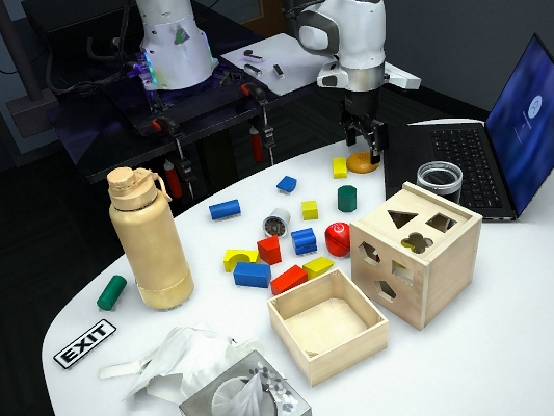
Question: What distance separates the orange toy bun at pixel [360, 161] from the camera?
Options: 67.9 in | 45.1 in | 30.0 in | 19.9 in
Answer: 45.1 in

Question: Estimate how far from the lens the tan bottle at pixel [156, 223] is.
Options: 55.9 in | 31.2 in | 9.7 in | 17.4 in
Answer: 31.2 in

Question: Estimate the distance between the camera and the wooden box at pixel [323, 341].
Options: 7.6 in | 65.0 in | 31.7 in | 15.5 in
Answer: 31.7 in

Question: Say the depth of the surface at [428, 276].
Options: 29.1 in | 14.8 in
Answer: 29.1 in

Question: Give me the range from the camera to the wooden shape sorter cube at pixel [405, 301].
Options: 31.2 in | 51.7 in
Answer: 31.2 in

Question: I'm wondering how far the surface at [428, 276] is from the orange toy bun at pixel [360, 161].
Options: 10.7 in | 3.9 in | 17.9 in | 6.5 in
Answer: 17.9 in

